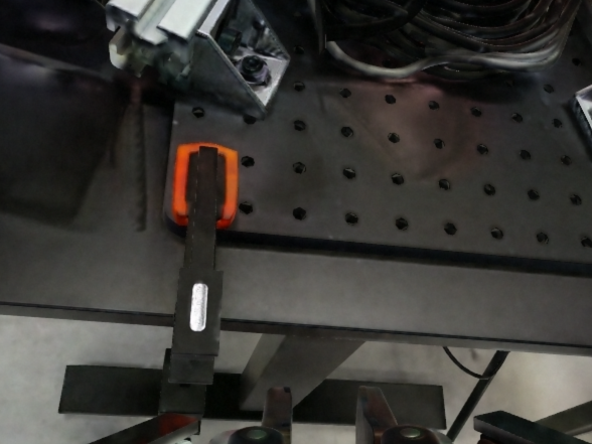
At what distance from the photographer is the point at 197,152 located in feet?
0.893

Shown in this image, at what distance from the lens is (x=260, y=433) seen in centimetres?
12.5

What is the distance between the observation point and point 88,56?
0.309 metres

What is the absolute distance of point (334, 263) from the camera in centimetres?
28.4

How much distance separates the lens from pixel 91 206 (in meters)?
0.272

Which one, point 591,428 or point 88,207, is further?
point 591,428

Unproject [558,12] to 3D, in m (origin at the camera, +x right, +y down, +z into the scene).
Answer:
(0.152, -0.121, 0.345)

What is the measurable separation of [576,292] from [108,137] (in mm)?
248

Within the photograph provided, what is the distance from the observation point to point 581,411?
39.2cm

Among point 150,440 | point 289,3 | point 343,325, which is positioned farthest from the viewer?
point 289,3

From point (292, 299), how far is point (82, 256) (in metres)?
0.095

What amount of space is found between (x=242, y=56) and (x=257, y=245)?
0.101 metres

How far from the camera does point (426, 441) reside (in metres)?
0.120

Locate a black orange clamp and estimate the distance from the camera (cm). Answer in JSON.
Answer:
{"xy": [201, 292], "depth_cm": 21.8}

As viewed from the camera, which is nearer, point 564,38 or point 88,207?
point 88,207

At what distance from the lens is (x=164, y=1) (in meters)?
0.284

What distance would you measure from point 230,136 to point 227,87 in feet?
0.077

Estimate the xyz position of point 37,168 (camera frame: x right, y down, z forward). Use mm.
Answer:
(-119, -25, 275)
